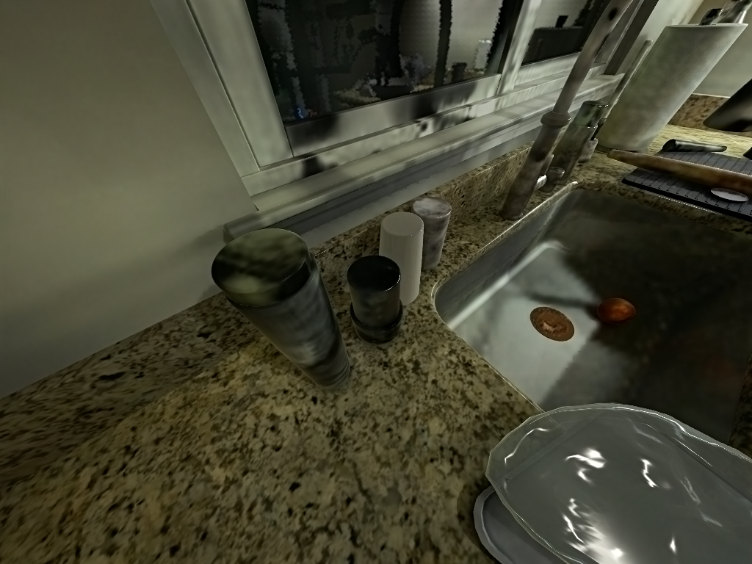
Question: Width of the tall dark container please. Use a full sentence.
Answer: To grasp the tall dark container, the gripper must open about 0.067m.

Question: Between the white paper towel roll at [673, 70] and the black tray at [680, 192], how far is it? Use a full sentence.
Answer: The distance separating the black tray at [680, 192] and the white paper towel roll at [673, 70] is roughly 0.362m.

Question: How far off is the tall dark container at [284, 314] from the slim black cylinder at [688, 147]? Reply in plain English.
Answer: Straight-line distance, the slim black cylinder at [688, 147] to the tall dark container at [284, 314]: 1.336m.

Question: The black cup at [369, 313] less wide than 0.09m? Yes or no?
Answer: yes

